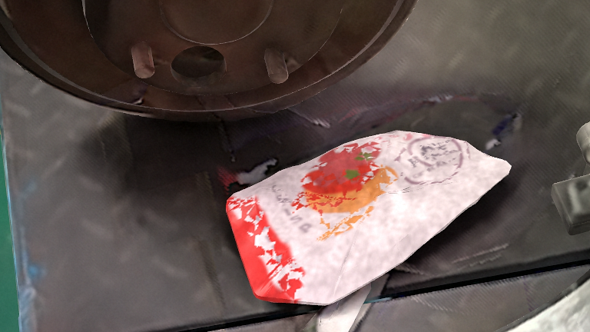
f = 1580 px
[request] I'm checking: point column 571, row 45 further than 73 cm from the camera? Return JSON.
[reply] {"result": true}
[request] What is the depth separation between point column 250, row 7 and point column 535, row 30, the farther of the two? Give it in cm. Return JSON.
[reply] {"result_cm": 16.6}
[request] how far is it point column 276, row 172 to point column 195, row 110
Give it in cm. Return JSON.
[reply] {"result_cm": 6.7}
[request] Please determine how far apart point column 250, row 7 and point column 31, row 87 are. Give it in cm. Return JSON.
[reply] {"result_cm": 21.6}
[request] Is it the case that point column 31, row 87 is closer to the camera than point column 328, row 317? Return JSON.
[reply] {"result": false}
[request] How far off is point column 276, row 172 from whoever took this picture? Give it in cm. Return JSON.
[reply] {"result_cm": 94.9}
